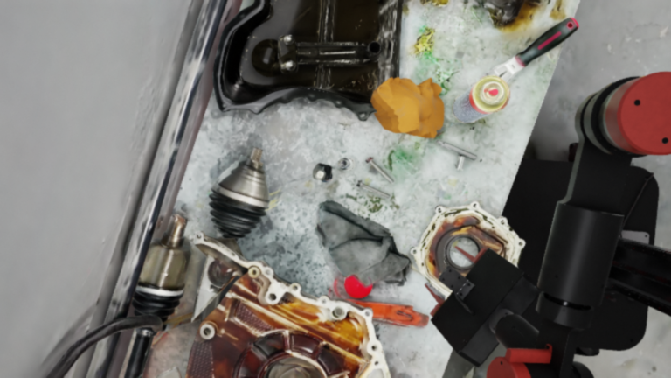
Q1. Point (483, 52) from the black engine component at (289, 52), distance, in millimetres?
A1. 350mm

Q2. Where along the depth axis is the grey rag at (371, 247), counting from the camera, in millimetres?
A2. 829mm

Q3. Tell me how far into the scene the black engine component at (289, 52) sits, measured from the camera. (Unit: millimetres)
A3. 822mm

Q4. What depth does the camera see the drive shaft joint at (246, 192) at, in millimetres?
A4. 787mm

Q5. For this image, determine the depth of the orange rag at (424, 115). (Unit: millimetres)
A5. 783mm

